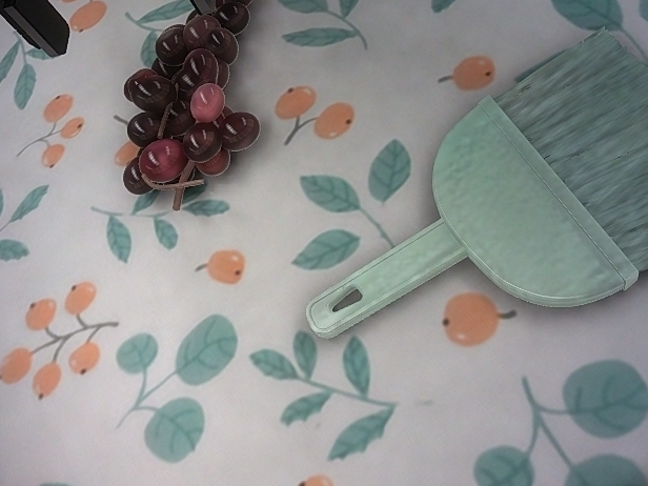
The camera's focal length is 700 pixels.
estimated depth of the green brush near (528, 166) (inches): 12.3
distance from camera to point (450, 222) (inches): 12.3
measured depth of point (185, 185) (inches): 13.6
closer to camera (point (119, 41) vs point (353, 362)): point (353, 362)
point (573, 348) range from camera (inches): 11.1
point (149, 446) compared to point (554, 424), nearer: point (554, 424)
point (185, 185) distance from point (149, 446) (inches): 4.9
